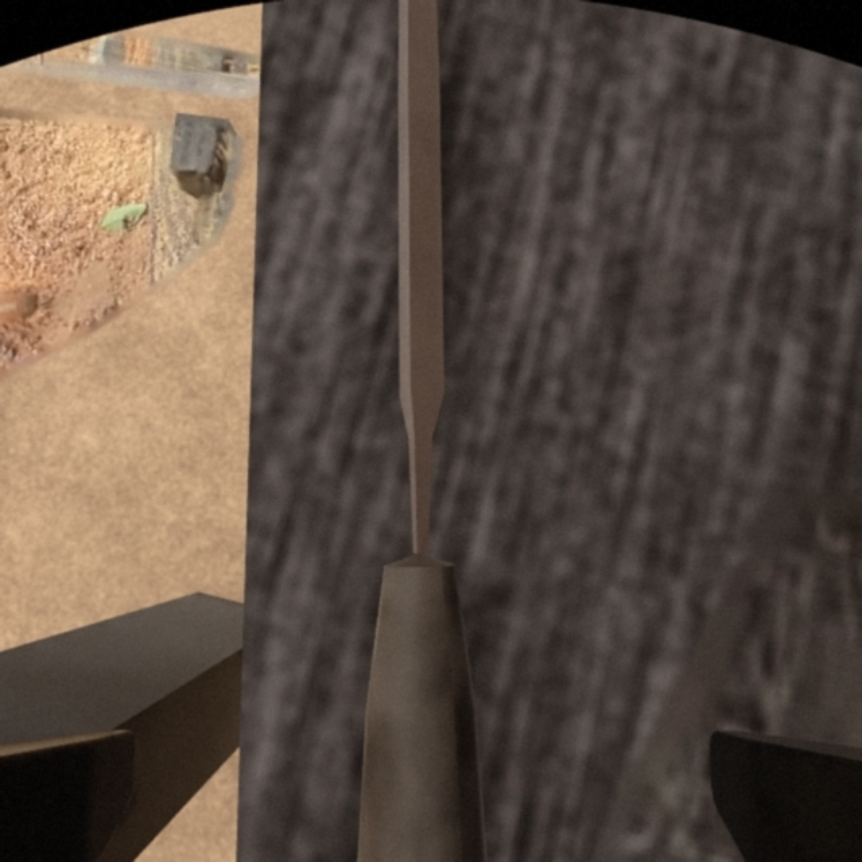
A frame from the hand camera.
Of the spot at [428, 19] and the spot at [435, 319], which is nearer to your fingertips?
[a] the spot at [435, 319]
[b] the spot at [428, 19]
a
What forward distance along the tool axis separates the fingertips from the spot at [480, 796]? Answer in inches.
0.2 inches
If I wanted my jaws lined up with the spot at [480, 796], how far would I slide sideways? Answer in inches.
0.4 inches right
